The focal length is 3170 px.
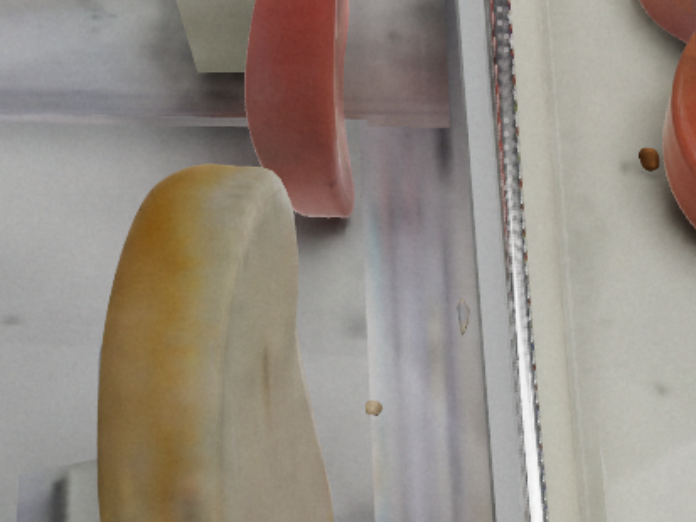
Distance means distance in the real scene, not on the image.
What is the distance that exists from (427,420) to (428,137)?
0.202 ft

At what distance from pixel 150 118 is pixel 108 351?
15.2cm

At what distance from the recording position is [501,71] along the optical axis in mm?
516

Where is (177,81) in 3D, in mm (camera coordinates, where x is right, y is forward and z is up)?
(-29, 545, 31)

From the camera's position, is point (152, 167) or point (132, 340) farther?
point (152, 167)

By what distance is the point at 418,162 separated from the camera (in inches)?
21.15

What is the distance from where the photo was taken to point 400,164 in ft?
1.761

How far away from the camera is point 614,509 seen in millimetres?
489

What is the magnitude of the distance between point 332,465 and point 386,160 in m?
0.064

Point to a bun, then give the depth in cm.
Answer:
(199, 452), 38.4 cm

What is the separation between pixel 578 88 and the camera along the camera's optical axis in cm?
54.8

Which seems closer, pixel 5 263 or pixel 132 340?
pixel 132 340

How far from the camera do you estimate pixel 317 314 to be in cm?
51.7

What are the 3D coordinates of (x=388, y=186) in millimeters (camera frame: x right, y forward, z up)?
(7, 533, 13)

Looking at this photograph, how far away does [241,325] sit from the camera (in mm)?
406

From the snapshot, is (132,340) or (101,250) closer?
(132,340)

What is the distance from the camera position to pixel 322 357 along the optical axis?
51.1cm

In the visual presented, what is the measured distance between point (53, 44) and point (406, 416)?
10.0 centimetres
